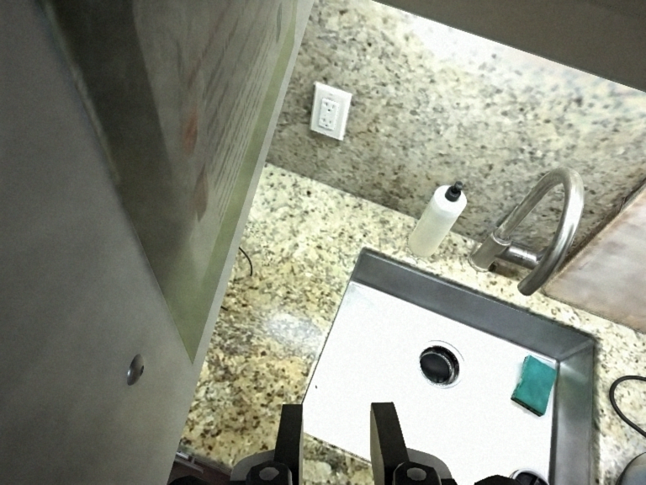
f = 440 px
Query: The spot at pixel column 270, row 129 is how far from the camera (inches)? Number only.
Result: 10.4
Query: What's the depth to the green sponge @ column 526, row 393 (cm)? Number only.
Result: 95.7
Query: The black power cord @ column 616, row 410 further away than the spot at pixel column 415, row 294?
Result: No
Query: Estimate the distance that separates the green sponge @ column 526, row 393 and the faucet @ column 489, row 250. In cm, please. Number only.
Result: 33.4
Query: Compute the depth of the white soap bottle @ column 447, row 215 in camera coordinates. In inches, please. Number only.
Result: 32.0
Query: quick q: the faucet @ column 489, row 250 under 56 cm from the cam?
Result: No
